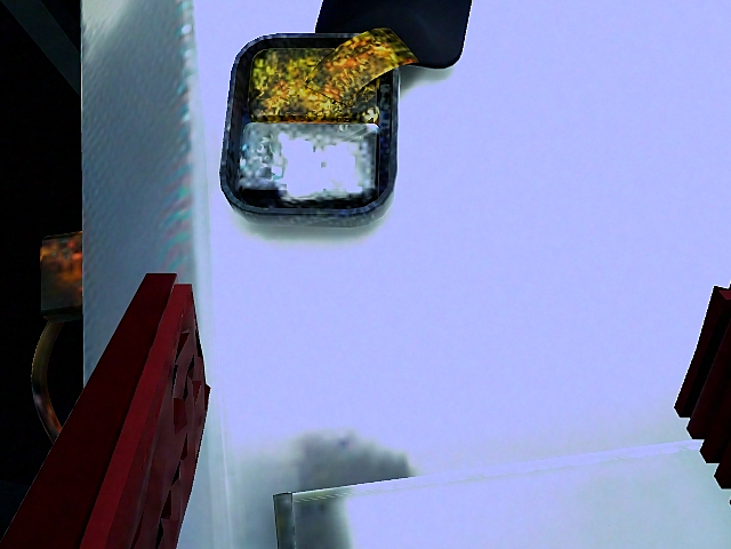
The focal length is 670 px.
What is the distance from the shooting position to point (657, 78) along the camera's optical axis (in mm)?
160

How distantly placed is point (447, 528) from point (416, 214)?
0.069m

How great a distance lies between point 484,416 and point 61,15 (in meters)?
0.815

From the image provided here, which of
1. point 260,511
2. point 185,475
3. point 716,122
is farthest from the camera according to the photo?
point 716,122

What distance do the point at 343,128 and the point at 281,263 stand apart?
0.107 ft

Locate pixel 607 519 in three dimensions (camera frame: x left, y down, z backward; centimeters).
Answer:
(-3.8, 3.9, -10.8)

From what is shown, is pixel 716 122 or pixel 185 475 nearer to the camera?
pixel 185 475

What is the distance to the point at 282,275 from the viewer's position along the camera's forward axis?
14.8 cm

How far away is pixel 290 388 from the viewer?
14.1cm

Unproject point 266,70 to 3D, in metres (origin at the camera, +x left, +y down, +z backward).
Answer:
(0.023, -0.047, -0.153)

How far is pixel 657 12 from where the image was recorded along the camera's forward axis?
0.543 ft

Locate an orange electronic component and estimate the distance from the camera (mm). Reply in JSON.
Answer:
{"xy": [53, 252], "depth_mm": 254}

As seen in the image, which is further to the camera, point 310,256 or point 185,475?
point 310,256

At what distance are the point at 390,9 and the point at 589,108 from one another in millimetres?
53

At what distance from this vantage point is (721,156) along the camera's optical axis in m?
0.153

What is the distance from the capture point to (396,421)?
138 mm

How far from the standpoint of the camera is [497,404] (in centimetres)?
13.8

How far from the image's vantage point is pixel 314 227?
0.498ft
